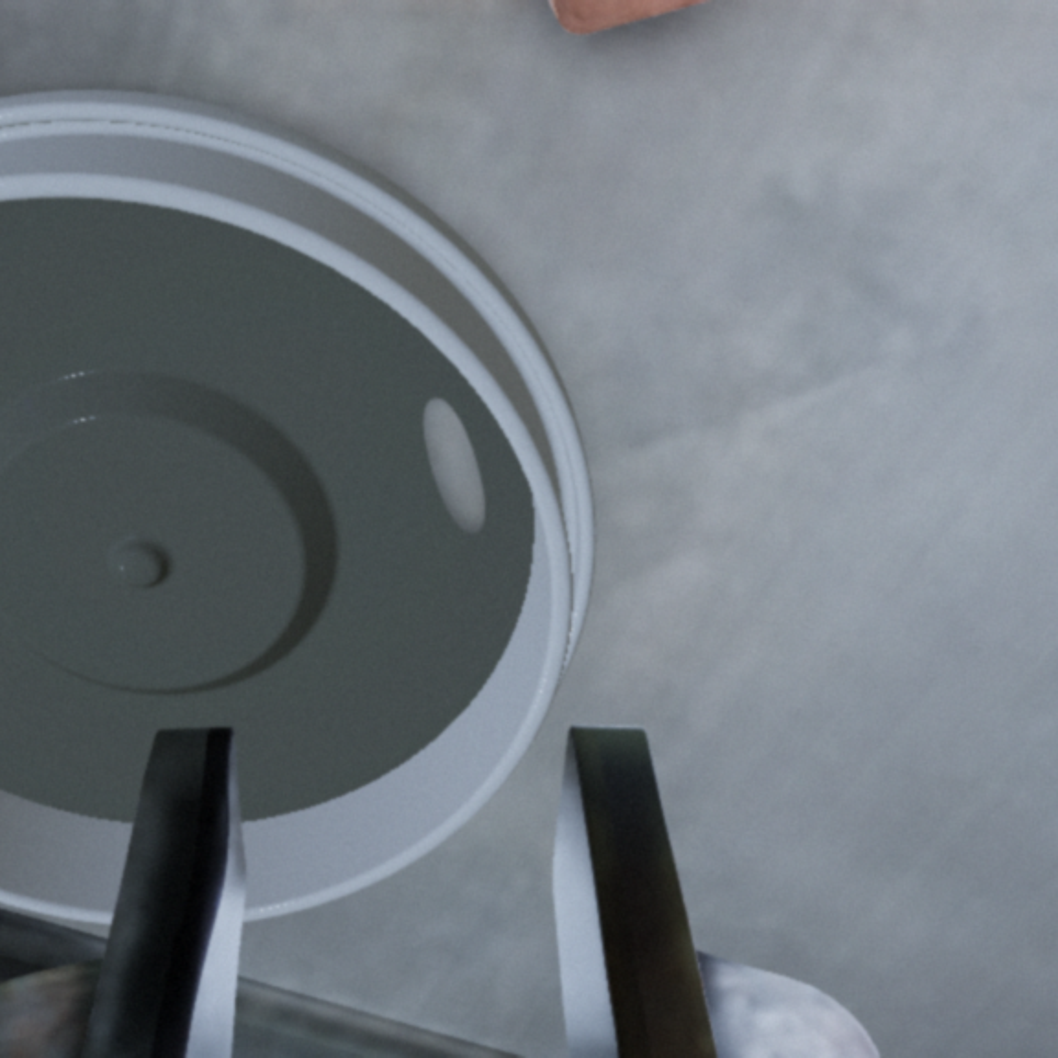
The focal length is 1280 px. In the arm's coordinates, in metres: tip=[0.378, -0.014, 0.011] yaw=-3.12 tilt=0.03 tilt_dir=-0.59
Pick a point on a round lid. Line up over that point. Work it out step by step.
Round lid: at (85, 326)
Going straight down, the gripper lands at: (406, 557)
Gap right in the picture ≈ -0.036 m
Gap up in the picture ≈ 0.031 m
Picture right, in the arm's axes = (cos(yaw), sin(yaw)) = (cos(-3.12), sin(-3.12)) = (-1.000, -0.022)
Picture up, in the arm's axes = (-sin(yaw), cos(yaw)) = (0.022, -1.000)
Move = gap right × picture right + gap up × picture up = -0.036 × (-1.000, -0.022) + 0.031 × (0.022, -1.000) = (0.037, -0.030) m
Goal = tip + move = (0.378, -0.014) + (0.037, -0.030) = (0.415, -0.044) m
Distance to move = √(0.037² + (-0.030)²) = 0.048 m
Lined up before moving (within 0.02 m)? 0.048 ≥ 0.02, so no
